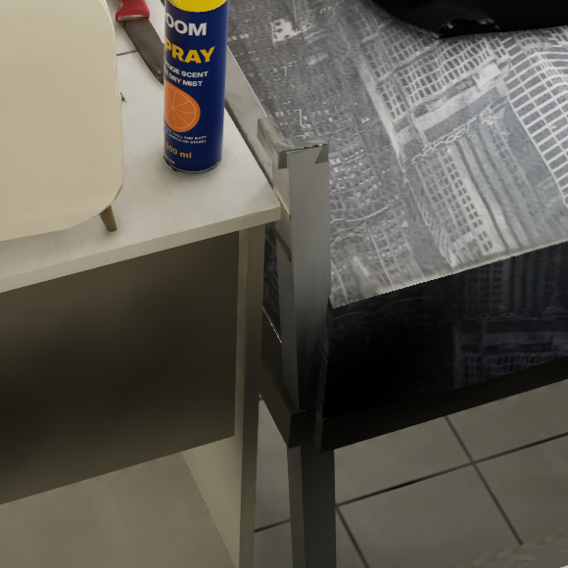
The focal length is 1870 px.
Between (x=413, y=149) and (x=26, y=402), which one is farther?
(x=413, y=149)

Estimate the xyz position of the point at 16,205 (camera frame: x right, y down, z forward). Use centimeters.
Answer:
(-23.7, -7.0, 165.1)

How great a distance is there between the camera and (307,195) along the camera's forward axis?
1754 millimetres

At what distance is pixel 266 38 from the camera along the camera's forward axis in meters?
2.113

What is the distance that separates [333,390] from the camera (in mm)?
1979

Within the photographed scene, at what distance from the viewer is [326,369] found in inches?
76.83

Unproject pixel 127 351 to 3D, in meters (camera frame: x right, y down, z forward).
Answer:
(-0.156, 0.067, 1.872)

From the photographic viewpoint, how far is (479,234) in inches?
75.62

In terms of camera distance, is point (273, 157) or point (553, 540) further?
point (553, 540)

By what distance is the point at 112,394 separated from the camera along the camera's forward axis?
1907mm

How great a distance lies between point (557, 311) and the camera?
2.017 metres

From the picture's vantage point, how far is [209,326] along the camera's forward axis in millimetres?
1894

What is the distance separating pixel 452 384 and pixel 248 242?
35.6cm

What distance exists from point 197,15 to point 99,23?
13.5 centimetres

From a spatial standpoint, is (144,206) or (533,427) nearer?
(144,206)

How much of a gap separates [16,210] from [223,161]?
0.791 feet

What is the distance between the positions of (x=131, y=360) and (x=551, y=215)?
0.460 meters
